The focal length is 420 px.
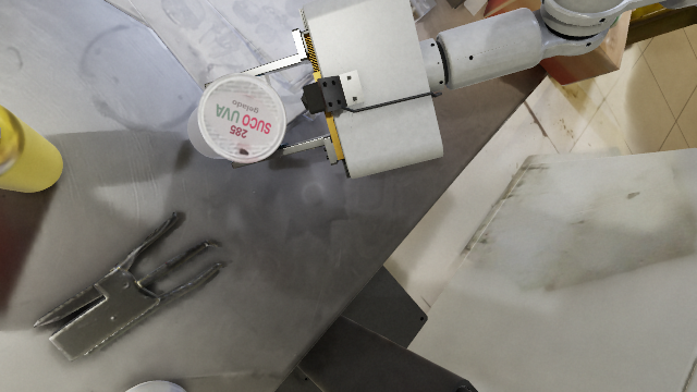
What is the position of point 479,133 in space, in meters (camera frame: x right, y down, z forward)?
(0.213, -0.102, 0.674)

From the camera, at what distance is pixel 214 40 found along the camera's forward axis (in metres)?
0.48

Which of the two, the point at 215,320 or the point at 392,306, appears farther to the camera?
the point at 392,306

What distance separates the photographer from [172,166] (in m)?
0.46

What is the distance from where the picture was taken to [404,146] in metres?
0.37

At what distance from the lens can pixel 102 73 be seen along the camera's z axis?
0.43 m

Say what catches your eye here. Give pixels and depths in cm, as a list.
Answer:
- sealed drink cup (244,132): 35.1 cm

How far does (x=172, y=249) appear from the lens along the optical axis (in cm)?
45.9

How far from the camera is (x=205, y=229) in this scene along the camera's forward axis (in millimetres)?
476

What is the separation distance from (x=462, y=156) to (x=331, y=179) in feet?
0.76

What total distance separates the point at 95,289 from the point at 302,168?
10.23 inches

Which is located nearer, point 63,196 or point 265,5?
point 63,196

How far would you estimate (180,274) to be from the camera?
1.516ft

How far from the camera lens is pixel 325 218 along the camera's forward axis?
0.54 meters

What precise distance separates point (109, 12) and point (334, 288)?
408 mm

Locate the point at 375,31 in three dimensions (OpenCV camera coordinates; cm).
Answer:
(2.2, -13.8, 34.8)

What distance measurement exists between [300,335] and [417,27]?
470 millimetres

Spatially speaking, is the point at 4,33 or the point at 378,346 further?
the point at 378,346
